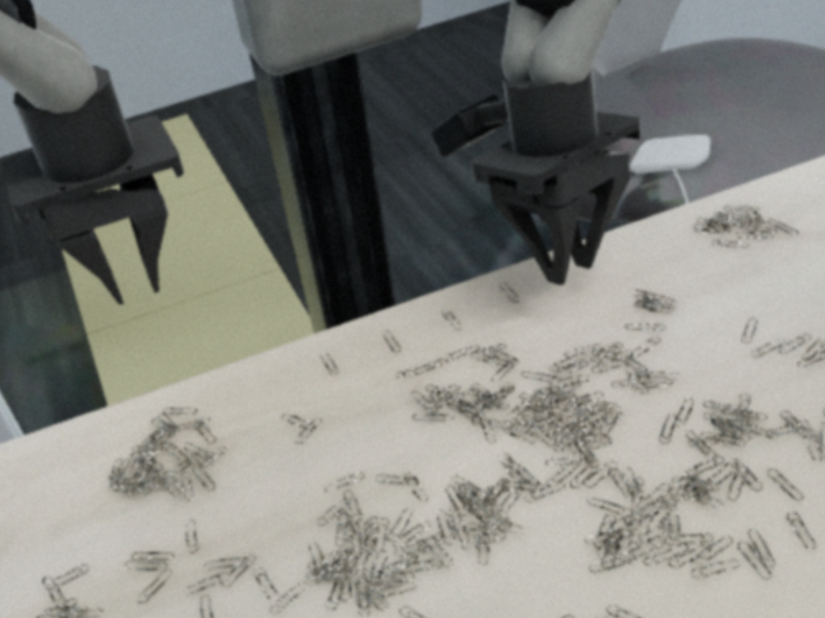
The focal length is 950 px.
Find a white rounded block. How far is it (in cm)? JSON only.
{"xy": [692, 156], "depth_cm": 125.7}
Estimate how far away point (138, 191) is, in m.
0.57
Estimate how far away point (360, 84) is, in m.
1.07
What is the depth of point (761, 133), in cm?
130.1
